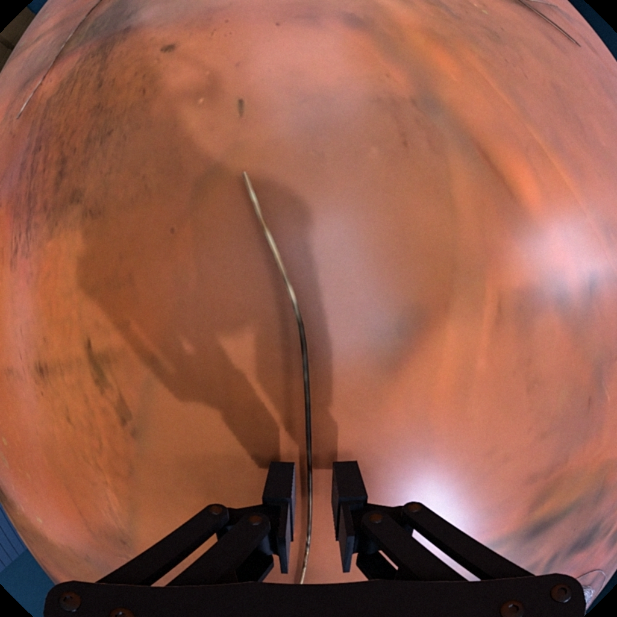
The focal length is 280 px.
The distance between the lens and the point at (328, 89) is 0.089 meters.
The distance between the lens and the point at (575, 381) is 0.091 meters.
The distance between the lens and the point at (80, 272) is 0.090 meters.
